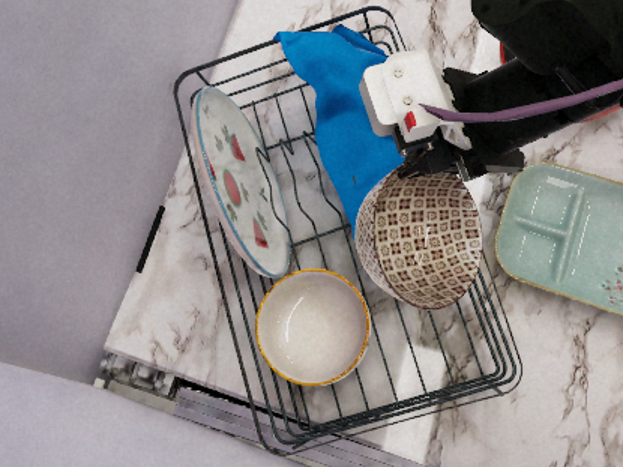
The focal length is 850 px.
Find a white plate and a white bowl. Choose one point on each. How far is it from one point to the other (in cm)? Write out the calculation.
White plate: at (245, 179), depth ≈ 91.8 cm
White bowl: at (293, 338), depth ≈ 87.9 cm
Difference in the image plane ≈ 16.9 cm
Depth difference = 91.8 − 87.9 = 3.9 cm
Total distance = √(difference in the image plane² + depth difference²) = √(16.9² + 3.9²) = 17.3 cm
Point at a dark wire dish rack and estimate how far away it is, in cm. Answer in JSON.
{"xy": [410, 401], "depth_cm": 84.9}
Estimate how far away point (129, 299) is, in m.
0.95
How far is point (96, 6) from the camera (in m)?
0.75
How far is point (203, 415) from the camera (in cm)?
89.9
